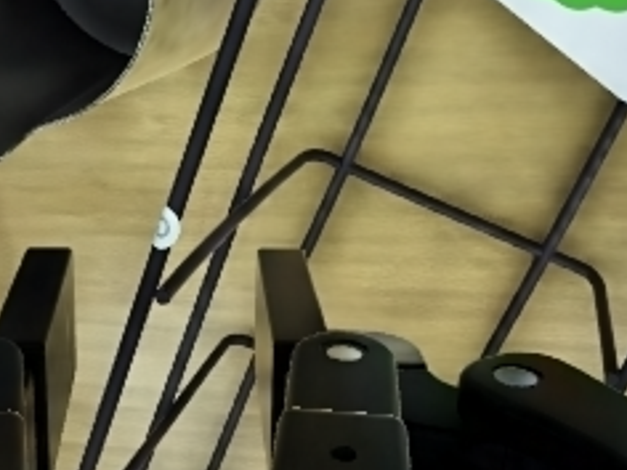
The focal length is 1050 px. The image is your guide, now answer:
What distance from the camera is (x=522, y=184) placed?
29.3 cm

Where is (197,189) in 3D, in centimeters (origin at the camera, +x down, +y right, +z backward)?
(-1.4, -3.5, -31.5)

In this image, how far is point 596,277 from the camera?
0.291 m

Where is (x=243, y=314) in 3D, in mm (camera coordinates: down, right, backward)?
(25, -22, -328)

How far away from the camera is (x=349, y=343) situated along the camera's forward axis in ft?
0.415

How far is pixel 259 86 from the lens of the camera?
0.977 feet

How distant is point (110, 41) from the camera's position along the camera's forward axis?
0.300m

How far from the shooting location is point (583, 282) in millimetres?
301

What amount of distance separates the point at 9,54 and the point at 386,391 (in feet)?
0.589

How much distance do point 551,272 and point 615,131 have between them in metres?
0.045

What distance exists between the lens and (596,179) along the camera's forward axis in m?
0.289

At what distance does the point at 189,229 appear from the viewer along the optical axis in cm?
32.1

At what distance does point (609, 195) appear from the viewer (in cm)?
29.0

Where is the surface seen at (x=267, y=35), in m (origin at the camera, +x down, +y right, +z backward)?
(-0.056, -0.013, -0.292)

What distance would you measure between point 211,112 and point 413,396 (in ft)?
0.252
